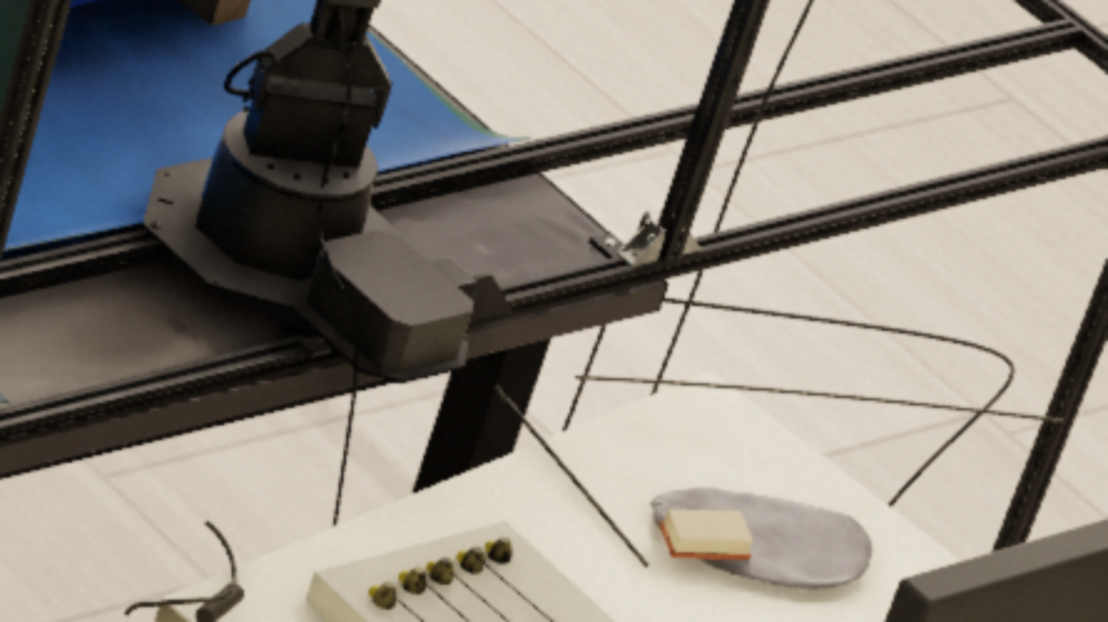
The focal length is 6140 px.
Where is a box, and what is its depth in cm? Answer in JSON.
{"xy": [466, 620], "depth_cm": 444.7}
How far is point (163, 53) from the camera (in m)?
5.023
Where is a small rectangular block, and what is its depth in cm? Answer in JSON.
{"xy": [683, 536], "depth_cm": 462.3}
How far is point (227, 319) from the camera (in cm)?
472.4
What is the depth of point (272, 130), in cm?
469.8
